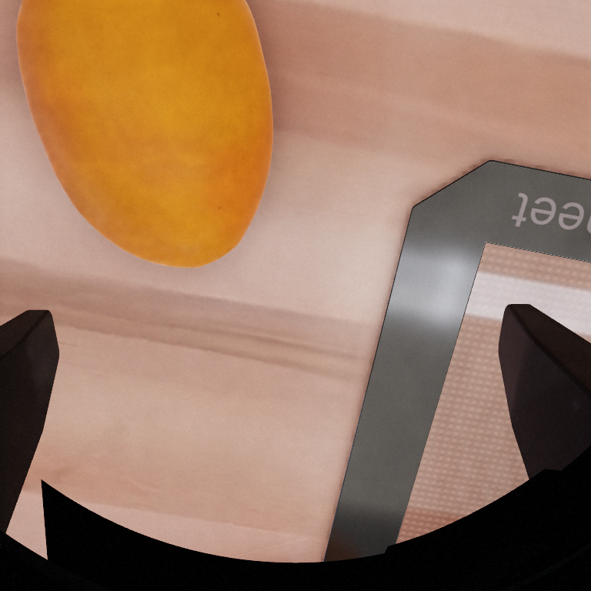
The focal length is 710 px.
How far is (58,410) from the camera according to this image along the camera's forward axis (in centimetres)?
24.8

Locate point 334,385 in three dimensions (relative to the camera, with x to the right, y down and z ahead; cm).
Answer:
(1.3, 3.1, 24.1)

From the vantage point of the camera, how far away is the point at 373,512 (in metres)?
0.257

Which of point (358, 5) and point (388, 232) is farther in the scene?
point (388, 232)

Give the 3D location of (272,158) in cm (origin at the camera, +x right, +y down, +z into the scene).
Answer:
(-0.7, -4.1, 21.2)

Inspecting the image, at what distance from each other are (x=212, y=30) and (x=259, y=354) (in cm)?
11.2

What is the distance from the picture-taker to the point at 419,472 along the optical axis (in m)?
0.250

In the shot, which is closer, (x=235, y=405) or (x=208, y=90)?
(x=208, y=90)

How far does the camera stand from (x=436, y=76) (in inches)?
7.95

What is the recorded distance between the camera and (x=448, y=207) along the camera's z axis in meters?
0.214

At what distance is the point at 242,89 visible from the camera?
0.163 metres

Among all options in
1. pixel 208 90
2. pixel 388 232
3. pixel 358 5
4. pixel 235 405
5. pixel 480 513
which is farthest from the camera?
pixel 235 405

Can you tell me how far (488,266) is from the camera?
0.221 m

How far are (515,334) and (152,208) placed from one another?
8.8 cm

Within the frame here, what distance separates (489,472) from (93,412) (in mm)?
140

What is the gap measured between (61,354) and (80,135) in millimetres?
104

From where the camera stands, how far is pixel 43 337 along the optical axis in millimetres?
118
